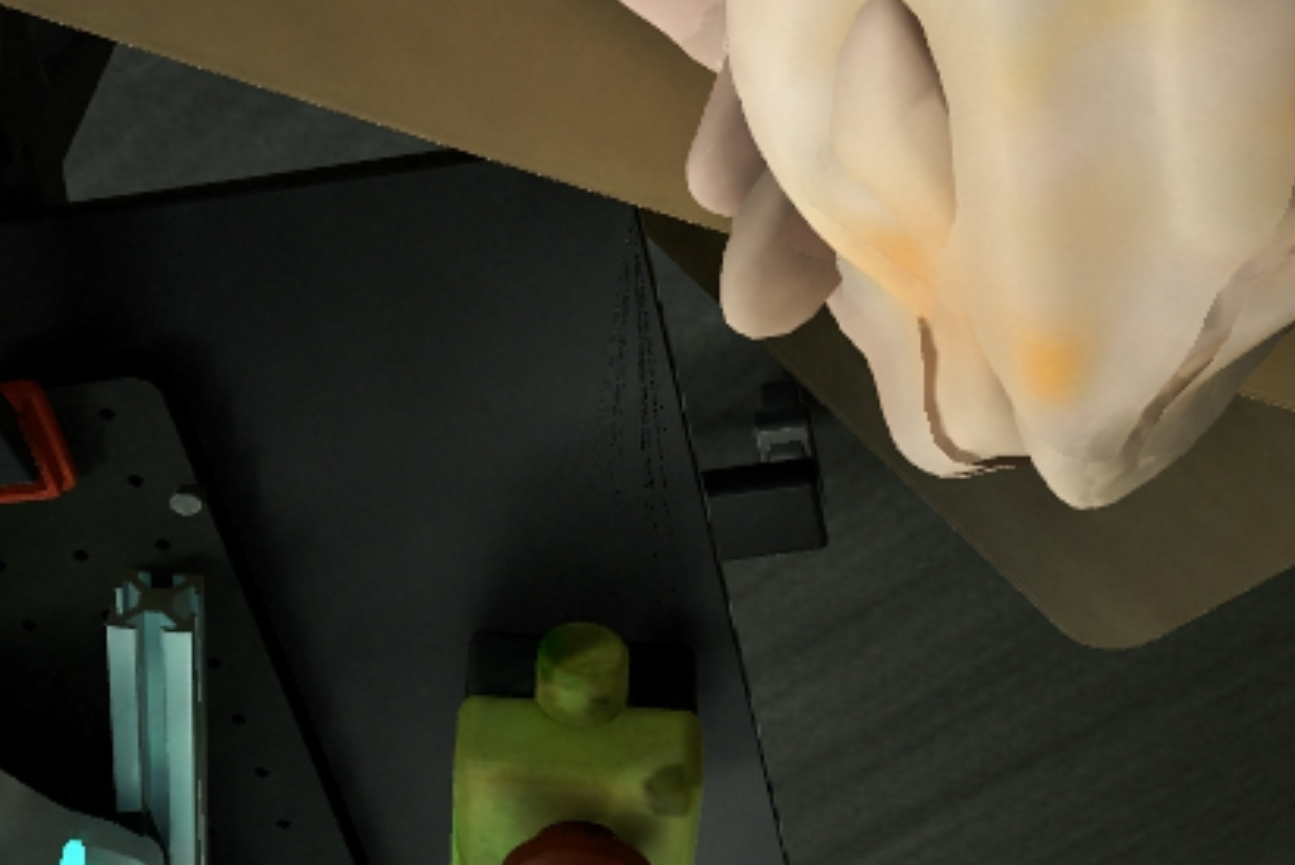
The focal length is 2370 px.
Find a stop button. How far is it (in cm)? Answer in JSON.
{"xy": [554, 787], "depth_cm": 69.3}
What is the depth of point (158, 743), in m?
0.728
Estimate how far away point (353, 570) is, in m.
0.721
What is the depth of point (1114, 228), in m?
0.303
